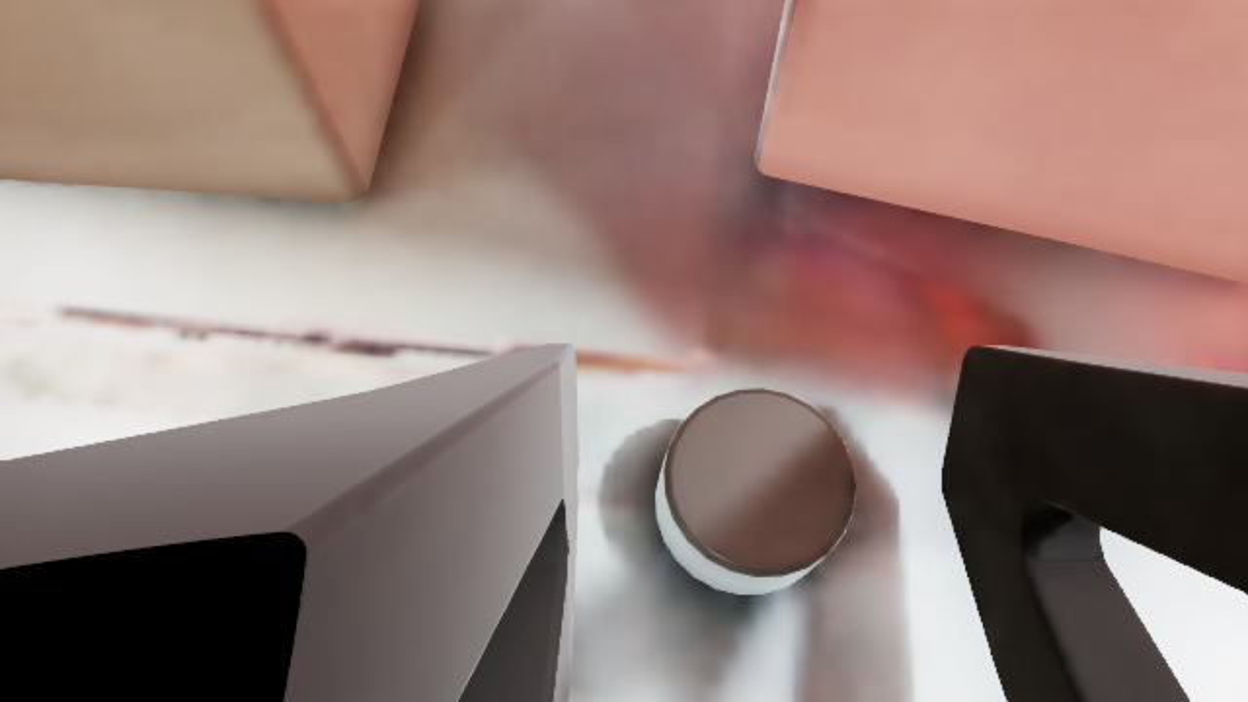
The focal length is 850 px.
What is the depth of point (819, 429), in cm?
7.5
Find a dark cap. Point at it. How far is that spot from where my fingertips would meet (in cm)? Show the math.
Where the fingertips would meet: at (764, 415), depth: about 7.4 cm
Dark cap: at (763, 463), depth: about 7.4 cm
Forward = object depth - fingertip depth = 7.4 - 7.4 = 0.0 cm
Right of the fingertips: about 0.0 cm
Down from the fingertips: about 0.4 cm
Total distance = sqrt(forward^2 + right^2 + down^2) = sqrt(0.0^2 + 0.0^2 + 0.4^2) = 0.4 cm
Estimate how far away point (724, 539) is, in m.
0.071
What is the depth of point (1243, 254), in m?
0.088
